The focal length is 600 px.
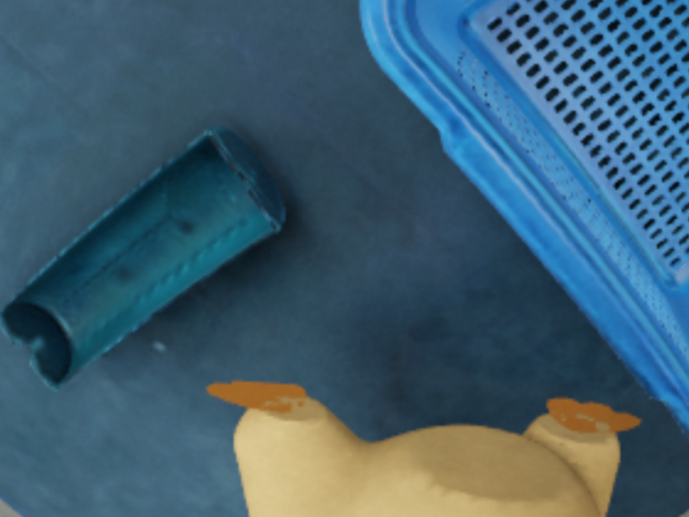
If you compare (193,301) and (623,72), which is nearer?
(623,72)

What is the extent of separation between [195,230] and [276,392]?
15.4 centimetres

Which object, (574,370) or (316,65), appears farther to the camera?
(574,370)

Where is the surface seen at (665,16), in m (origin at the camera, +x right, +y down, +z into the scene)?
(0.157, -0.128, 0.259)

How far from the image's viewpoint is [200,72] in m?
0.299

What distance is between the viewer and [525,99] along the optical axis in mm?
283

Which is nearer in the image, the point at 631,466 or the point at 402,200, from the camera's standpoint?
the point at 402,200

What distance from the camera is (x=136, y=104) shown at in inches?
12.06

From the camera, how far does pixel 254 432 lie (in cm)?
17.3

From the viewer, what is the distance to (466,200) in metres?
0.309

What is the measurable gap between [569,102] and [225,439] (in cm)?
28.5

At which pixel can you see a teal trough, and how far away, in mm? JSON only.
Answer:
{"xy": [146, 235], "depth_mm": 327}

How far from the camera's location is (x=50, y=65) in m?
0.302

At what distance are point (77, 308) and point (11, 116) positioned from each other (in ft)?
0.402

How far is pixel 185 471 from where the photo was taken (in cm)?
38.3

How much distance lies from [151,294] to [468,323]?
7.05 inches

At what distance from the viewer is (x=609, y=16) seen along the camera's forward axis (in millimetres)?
265

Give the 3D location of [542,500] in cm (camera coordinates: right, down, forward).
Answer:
(4.7, 5.8, 13.1)
